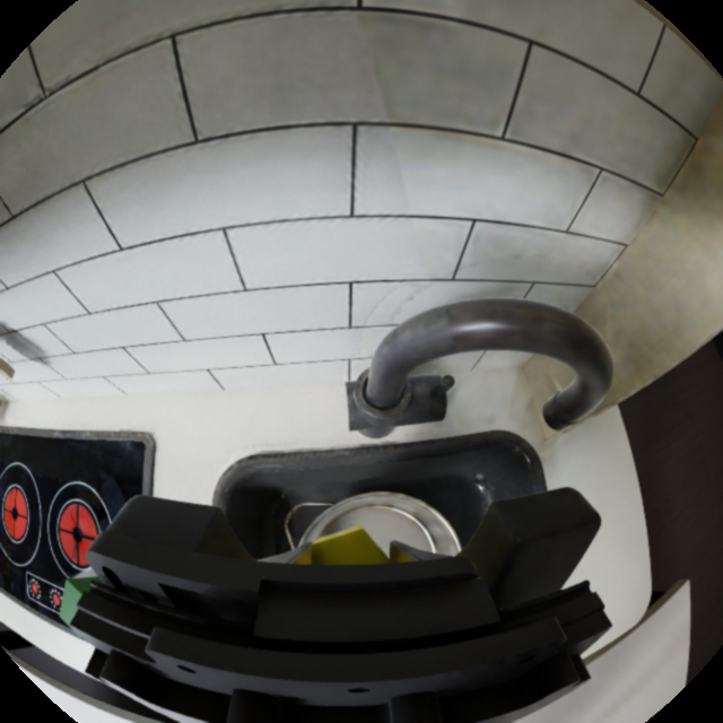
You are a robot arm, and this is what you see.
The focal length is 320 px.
> sideways + vertical offset from gripper axis to the tap lever
(in mm) Use signs: + is left and up.
[-56, 55]
> What's the depth of the tap lever in this frame (mm)?
187
